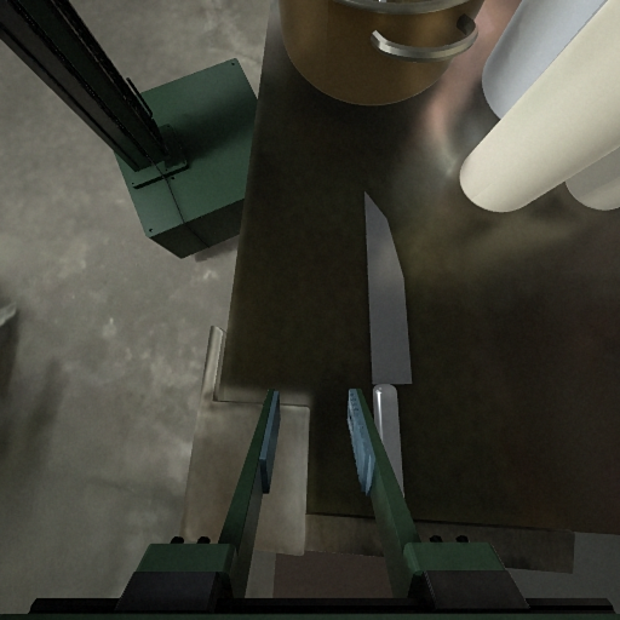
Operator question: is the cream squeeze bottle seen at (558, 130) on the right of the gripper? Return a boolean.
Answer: True
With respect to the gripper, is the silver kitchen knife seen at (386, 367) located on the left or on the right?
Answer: Right
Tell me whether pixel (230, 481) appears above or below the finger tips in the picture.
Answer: Below
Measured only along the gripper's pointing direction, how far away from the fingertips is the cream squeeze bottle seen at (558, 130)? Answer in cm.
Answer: 6.2 centimetres
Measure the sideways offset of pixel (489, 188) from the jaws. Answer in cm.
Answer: Right 15.6 centimetres
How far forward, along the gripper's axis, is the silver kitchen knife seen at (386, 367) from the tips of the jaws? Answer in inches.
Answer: 2.2 inches
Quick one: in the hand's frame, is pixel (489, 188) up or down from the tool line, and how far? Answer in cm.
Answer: Up 13.8 centimetres
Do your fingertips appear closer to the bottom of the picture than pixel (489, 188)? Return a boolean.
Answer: True
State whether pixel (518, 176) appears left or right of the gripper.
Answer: Right
